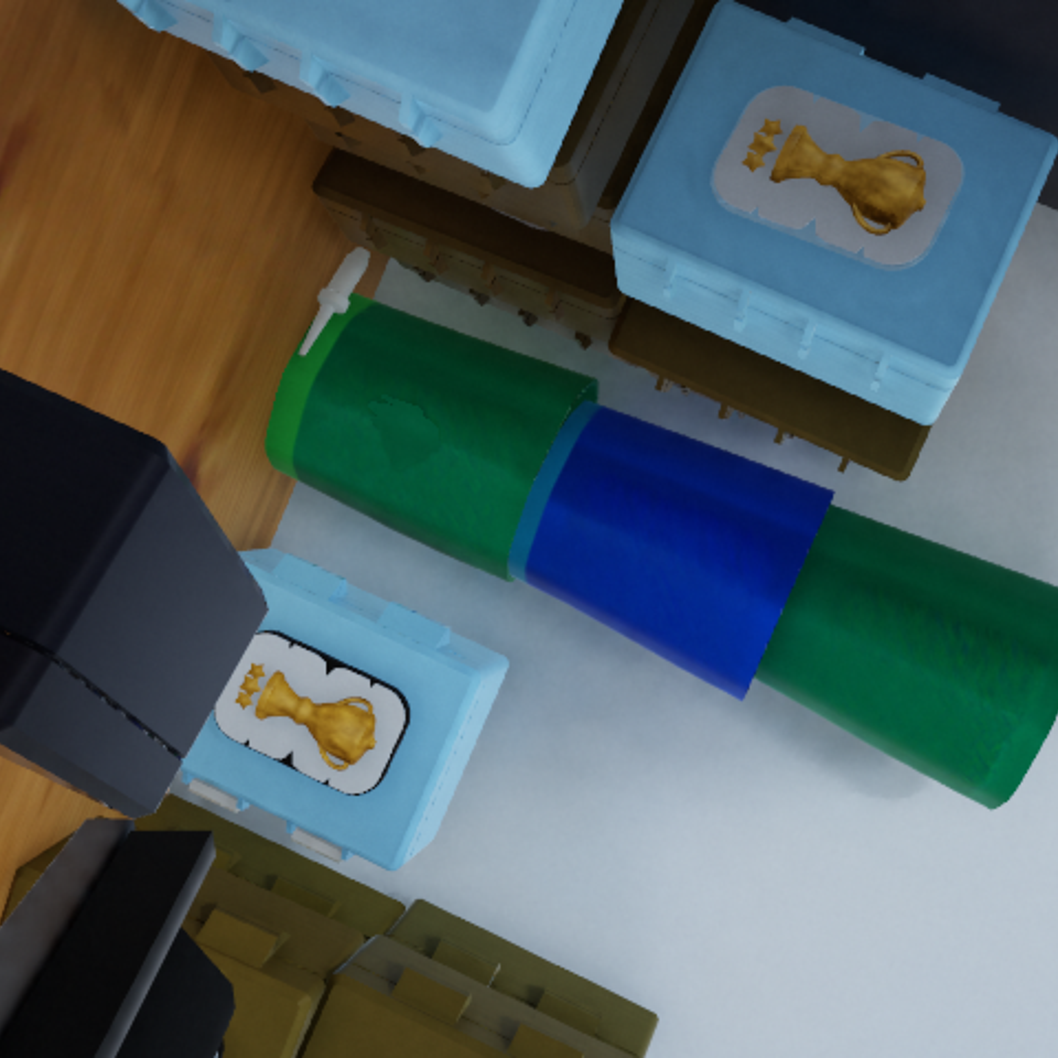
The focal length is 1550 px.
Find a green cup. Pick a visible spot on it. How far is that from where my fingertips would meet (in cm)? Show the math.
Where the fingertips would meet: pixel (654, 844), depth: about 15.9 cm
Green cup: pixel (970, 666), depth: about 58.4 cm
Ahead = object depth - fingertip depth = 58.4 - 15.9 = 42.5 cm
Right of the fingertips: about 11.0 cm
Down from the fingertips: about 2.0 cm
Distance = sqrt(ahead^2 + right^2 + down^2) = sqrt(42.5^2 + 11.0^2 + 2.0^2) = 43.9 cm
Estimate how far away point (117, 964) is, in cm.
12.5
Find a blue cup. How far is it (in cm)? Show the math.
Location: (724, 527)
Edges: (619, 634), (703, 443)
Size in pixels = sqrt((703 - 619)^2 + (634 - 443)^2) = 209 px
Actual size: about 8.5 cm
Depth = focal length * actual size / size in pixels = 1550 * 8.5 / 209 = 63.0 cm
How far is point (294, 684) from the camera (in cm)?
62.0
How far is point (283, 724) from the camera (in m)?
0.621
